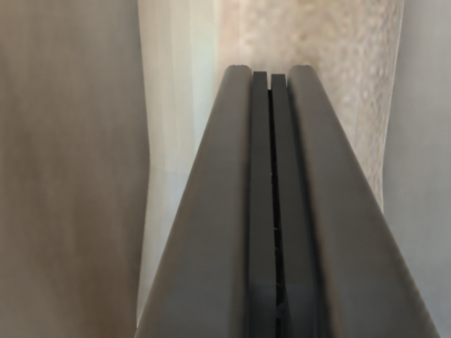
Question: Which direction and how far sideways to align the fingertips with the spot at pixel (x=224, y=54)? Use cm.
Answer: 0.8 centimeters to the left

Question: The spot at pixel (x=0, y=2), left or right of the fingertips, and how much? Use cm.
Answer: 7.1 centimeters to the left

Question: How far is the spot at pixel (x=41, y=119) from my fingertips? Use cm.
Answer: 9.4 centimeters

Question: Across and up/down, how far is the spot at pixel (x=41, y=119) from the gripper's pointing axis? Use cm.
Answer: 6.1 centimeters to the left; 2.3 centimeters down

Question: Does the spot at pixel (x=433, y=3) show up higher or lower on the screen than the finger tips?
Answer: higher

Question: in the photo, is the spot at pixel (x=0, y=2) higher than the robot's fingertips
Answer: yes

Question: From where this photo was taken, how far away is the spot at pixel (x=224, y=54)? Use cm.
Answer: 10.7 centimeters

